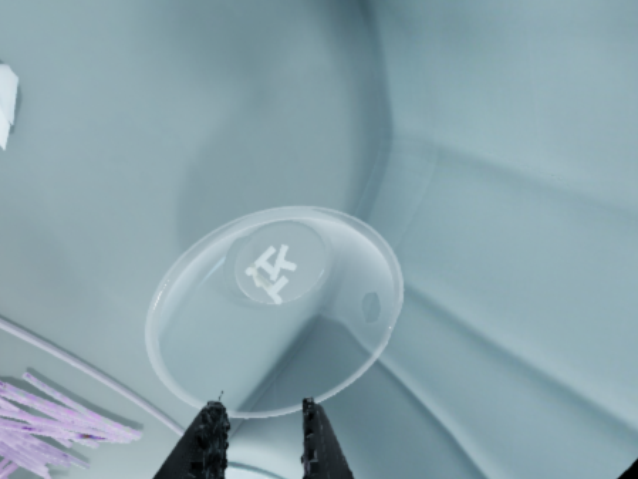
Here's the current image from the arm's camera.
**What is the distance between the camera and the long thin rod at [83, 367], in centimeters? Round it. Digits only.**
20

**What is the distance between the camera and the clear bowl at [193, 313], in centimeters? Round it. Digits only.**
19

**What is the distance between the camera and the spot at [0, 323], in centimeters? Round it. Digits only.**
18

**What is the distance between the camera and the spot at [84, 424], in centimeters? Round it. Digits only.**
22

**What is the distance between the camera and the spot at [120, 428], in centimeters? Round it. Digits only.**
23

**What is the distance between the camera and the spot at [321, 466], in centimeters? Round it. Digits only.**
8

